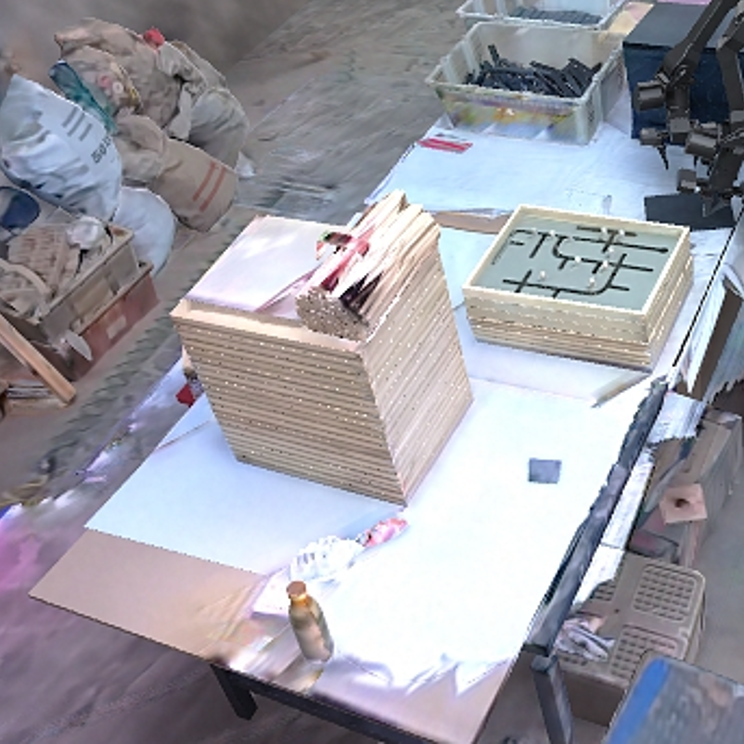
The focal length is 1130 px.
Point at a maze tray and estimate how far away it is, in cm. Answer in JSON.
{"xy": [675, 235], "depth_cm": 241.1}
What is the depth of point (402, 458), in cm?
207.6
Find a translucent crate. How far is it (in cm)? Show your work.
Pixel: (460, 111)
Edge pixels: (427, 76), (624, 87)
Apparent size = sqrt((624 - 427)^2 + (87 - 76)^2) = 197 px
True size ≈ 54.6 cm
Distance from the camera = focal length * true size / apparent size = 1130 * 54.6 / 197 = 313.2 cm
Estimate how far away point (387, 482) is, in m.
2.098
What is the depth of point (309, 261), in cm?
207.2
